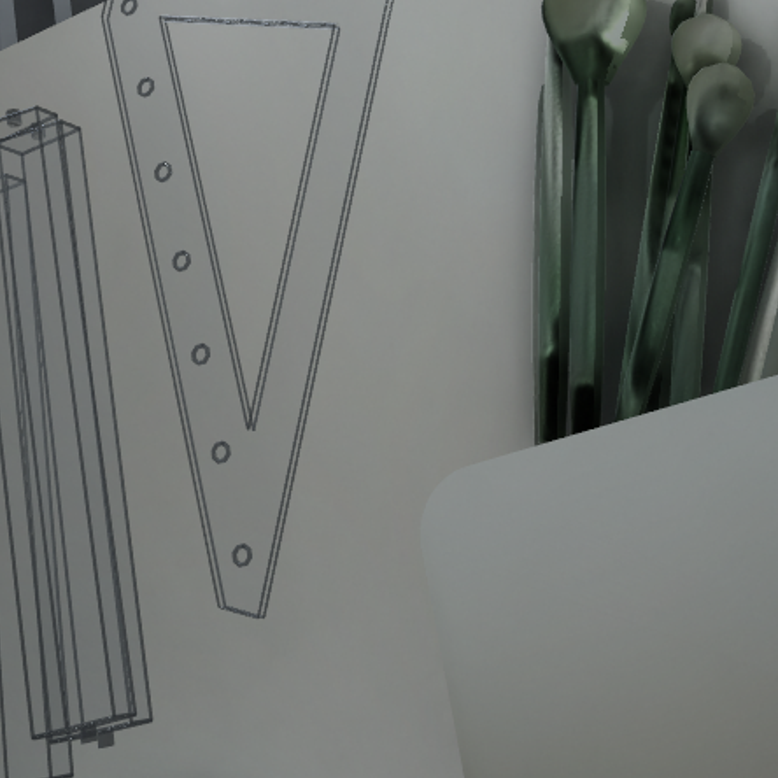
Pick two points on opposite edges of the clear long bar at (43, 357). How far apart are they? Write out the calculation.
True size ≈ 26.1 cm
Edge pixels: (16, 108), (85, 742)
Size in the image = sqrt((85 - 16)^2 + (742 - 108)^2) = 638 px
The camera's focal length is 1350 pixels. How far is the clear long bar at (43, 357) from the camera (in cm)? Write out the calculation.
Depth = focal length * true size / size in the image = 1350 * 26.1 / 638 = 55.2 cm
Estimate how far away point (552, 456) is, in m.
0.356
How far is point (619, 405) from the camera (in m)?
0.443
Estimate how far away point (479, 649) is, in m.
0.354
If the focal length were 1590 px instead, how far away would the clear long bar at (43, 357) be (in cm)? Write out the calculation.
Depth = focal length * true size / size in the image = 1590 * 26.1 / 638 = 65.0 cm
